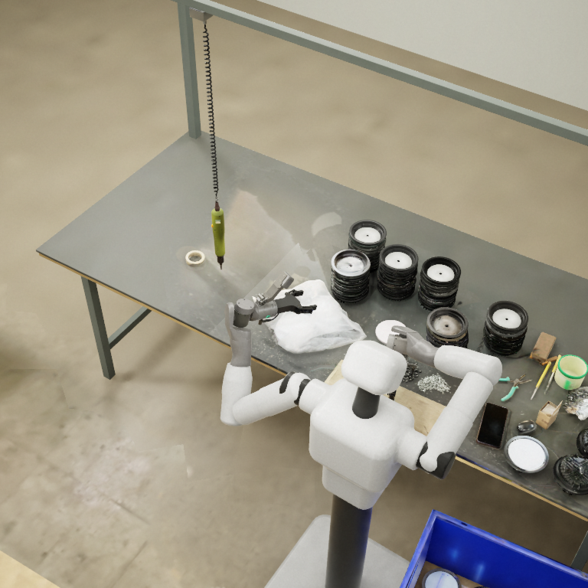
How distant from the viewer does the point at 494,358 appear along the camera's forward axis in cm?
244.7

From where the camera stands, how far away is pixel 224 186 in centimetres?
370.4

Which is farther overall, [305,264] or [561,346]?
[305,264]

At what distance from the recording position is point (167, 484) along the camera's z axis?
375.8 cm

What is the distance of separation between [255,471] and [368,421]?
5.012 ft

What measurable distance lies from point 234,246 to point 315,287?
42.7cm

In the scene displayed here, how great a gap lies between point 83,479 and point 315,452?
5.374ft

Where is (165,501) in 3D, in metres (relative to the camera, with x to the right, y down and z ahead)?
(-0.545, 0.883, 3.697)

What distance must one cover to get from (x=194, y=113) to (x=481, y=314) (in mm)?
1562

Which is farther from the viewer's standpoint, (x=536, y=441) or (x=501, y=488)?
(x=501, y=488)

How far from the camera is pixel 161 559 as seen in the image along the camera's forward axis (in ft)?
11.529

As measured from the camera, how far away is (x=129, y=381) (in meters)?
4.148

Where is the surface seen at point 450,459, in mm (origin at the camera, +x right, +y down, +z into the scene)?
(420, 445, 2338)

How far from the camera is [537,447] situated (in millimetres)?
2756

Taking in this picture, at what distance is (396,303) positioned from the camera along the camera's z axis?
323.3cm

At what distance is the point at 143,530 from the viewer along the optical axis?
3.601m

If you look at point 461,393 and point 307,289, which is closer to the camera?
point 461,393
